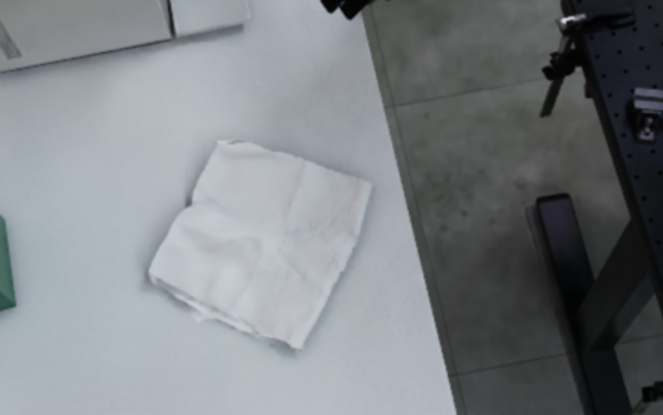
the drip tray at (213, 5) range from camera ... 4.3 feet
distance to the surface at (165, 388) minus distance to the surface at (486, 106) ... -3.5 feet
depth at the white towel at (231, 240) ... 3.9 feet
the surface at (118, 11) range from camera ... 4.1 feet
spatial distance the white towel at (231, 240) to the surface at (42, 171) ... 0.9 feet
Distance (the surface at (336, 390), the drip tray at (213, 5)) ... 1.7 feet
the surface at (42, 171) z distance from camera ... 4.2 feet
